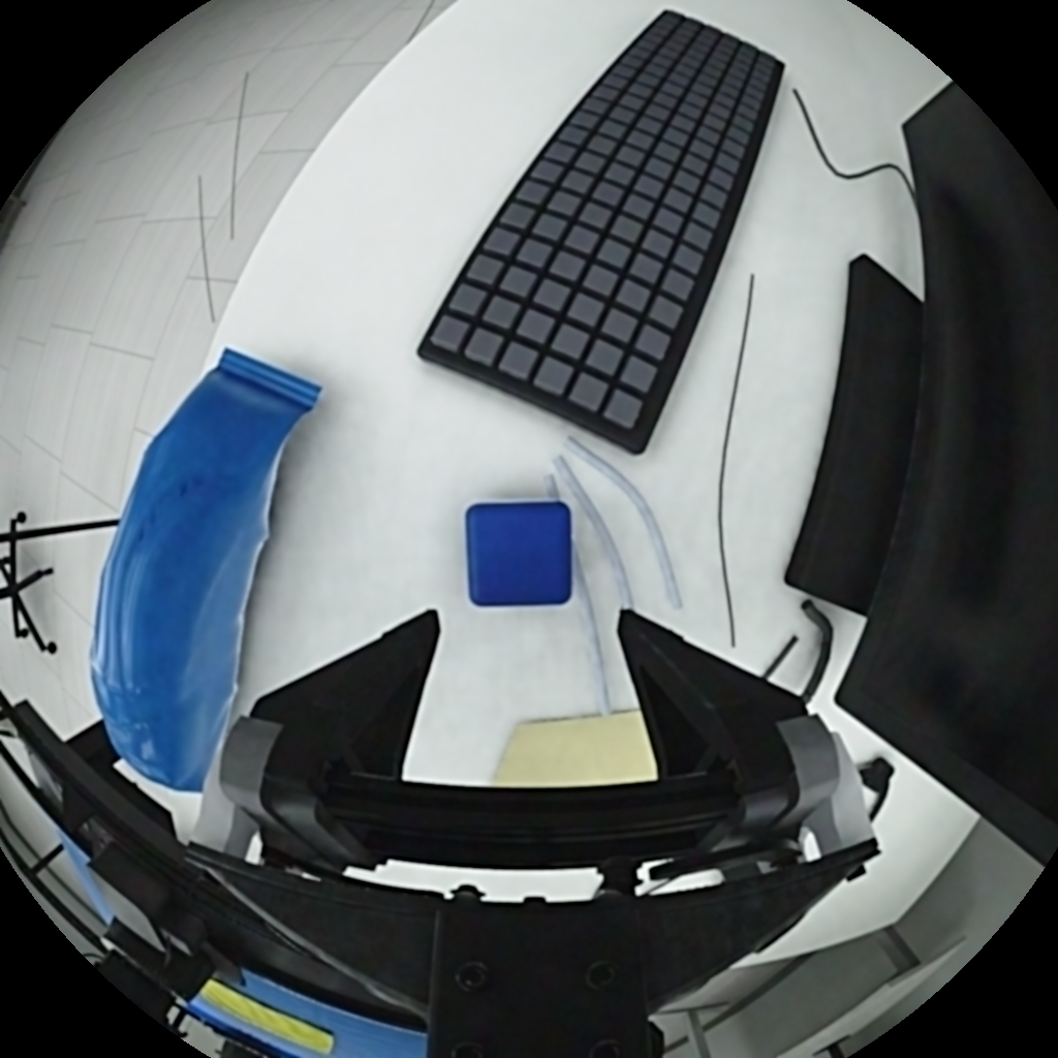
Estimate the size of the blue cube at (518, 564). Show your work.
Physical span ≈ 4.6 cm
Edges: (518, 500), (518, 607)
Span in the image = 607 - 500 = 107 px
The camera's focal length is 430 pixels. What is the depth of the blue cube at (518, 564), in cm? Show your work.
Depth = focal length × physical span / span in the image = 430 × 4.6 / 107 = 18.5 cm
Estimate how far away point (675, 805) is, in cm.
7.1
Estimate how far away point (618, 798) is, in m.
0.074
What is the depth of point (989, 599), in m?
0.097
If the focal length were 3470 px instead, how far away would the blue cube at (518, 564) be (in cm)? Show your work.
Depth = focal length × physical span / span in the image = 3470 × 4.6 / 107 = 149.2 cm
